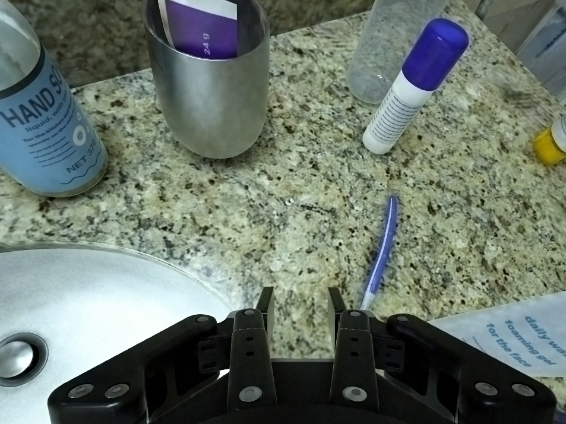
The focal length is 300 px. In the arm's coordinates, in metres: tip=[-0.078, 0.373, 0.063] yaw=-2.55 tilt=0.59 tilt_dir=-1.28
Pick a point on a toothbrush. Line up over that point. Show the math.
Toothbrush: at (380, 263)
Spot straight below the gripper: (282, 319)
Error right in the picture ≈ 0.085 m
Error up in the picture ≈ 0.049 m
Picture right, in the arm's axes = (cos(yaw), sin(yaw)) = (cos(-2.55), sin(-2.55)) = (-0.830, -0.558)
Picture up, in the arm's axes = (-sin(yaw), cos(yaw)) = (0.558, -0.830)
Move = error right * picture right + error up * picture up = 0.085 * (-0.830, -0.558) + 0.049 * (0.558, -0.830) = (-0.043, -0.088) m
New position = tip + move = (-0.078, 0.373) + (-0.043, -0.088) = (-0.121, 0.285) m
Length of the move = sqrt((-0.043)^2 + (-0.088)^2) = 0.098 m
Lined up before the move (within 0.02 m)? 0.098 >= 0.02, so no
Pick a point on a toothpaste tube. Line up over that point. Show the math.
Toothpaste tube: at (199, 13)
Spot straight below the gripper: (282, 319)
Error right in the picture ≈ -0.066 m
Error up in the picture ≈ 0.143 m
Picture right, in the arm's axes = (cos(yaw), sin(yaw)) = (cos(-2.55), sin(-2.55)) = (-0.830, -0.558)
Picture up, in the arm's axes = (-sin(yaw), cos(yaw)) = (0.558, -0.830)
Move = error right * picture right + error up * picture up = -0.066 * (-0.830, -0.558) + 0.143 * (0.558, -0.830) = (0.135, -0.082) m
New position = tip + move = (-0.078, 0.373) + (0.135, -0.082) = (0.057, 0.291) m
Length of the move = sqrt(0.135^2 + (-0.082)^2) = 0.158 m
Lined up before the move (within 0.02 m)? 0.158 >= 0.02, so no
